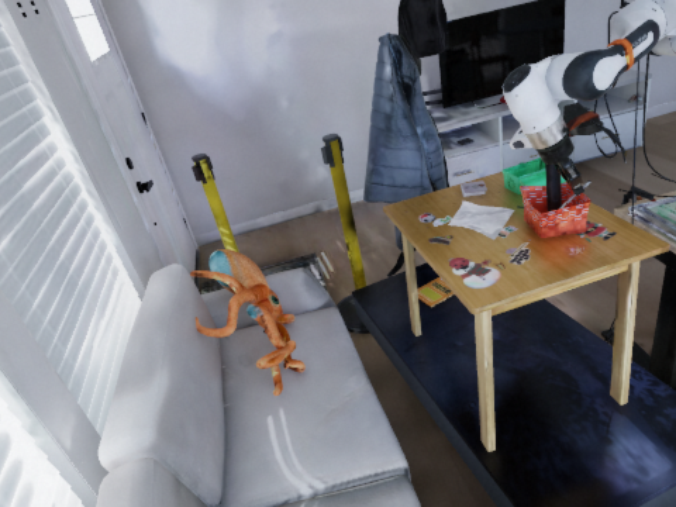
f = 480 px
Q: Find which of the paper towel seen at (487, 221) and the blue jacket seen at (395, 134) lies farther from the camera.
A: blue jacket
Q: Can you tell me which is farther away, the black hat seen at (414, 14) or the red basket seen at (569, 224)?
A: black hat
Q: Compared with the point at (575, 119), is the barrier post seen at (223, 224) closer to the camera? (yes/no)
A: no
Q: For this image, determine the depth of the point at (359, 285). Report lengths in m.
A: 2.50
